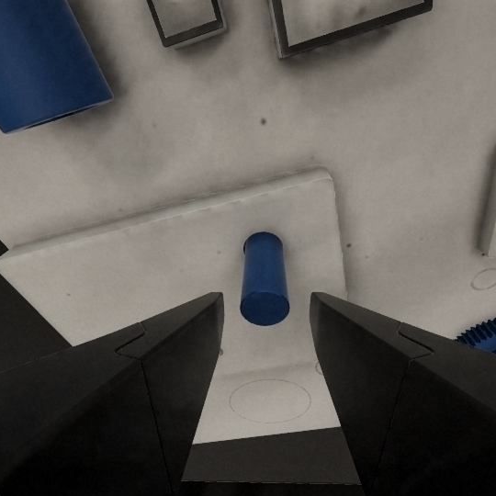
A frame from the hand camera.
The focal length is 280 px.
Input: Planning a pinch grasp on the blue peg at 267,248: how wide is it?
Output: about 1.5 centimeters
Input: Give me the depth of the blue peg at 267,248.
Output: about 10.7 centimeters
